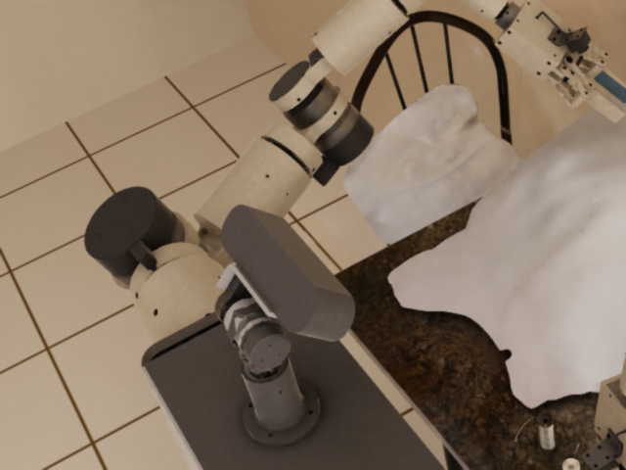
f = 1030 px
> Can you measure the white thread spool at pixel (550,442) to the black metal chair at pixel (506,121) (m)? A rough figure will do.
Looks like 1.0 m.
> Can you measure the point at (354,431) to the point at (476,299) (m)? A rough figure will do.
Looks like 0.7 m.
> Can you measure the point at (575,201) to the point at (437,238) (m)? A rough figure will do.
Looks like 0.3 m.
